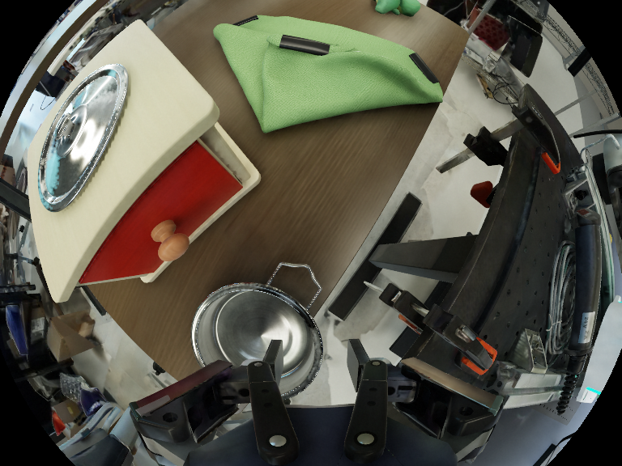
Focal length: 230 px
Q: What is the depth value of the pot lid at (79, 116)?
A) 14 cm B) 28 cm C) 7 cm
A: C
Q: Which has the lower depth value, the spot at (159, 210) or the green towel at (372, 71)?
A) the spot at (159, 210) B) the green towel at (372, 71)
A: A
Q: Q: distance between the spot at (354, 35) and the green towel at (372, 71)?
A) 15 cm B) 9 cm C) 25 cm D) 42 cm
A: B
Q: What's the z-distance of the spot at (129, 363) from the camera?
A) 83 cm B) 51 cm
A: A
Q: please estimate depth for the spot at (149, 136)
A) 12 cm B) 7 cm
A: B
